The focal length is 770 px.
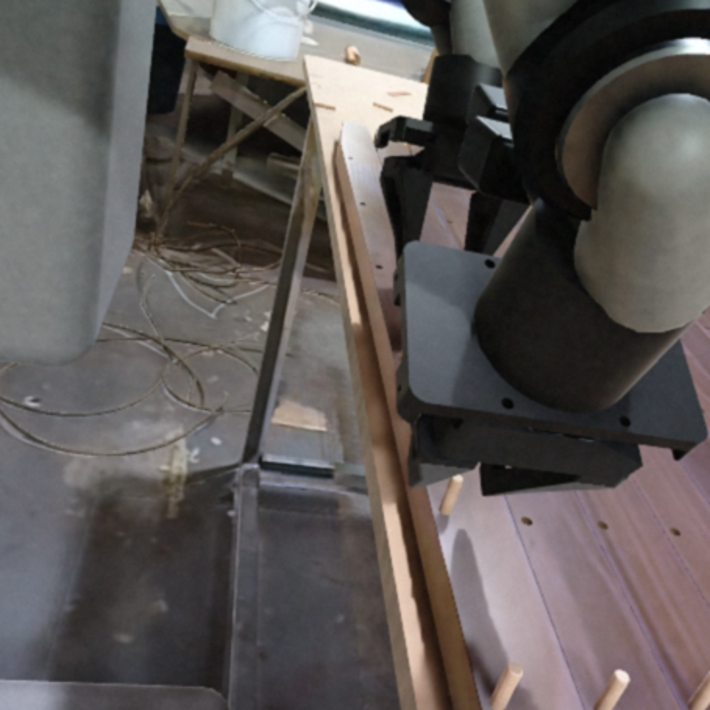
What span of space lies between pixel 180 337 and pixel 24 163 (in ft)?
5.88

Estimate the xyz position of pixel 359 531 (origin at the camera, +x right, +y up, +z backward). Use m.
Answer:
(0.011, -0.372, -1.616)

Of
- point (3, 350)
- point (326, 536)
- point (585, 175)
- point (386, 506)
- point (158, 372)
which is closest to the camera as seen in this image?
point (585, 175)

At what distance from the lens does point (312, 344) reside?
2.24m

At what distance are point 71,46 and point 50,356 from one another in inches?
5.99

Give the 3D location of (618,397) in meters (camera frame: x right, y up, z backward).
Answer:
(0.082, -0.013, -0.233)

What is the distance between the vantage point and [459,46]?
46.5 cm

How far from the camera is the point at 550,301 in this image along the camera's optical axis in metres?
0.21

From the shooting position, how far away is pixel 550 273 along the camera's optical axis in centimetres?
20.2

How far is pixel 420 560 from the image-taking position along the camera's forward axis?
34.1 centimetres

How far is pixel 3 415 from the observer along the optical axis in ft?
5.43

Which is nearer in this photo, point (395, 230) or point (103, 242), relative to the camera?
point (103, 242)

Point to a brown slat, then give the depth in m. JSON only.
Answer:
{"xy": [618, 521], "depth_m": 0.360}

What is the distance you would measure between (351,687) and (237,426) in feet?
2.35

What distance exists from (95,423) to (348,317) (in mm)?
1330

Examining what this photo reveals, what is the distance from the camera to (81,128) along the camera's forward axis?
1.127ft

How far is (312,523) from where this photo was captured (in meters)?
1.61

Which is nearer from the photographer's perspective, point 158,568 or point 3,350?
point 3,350
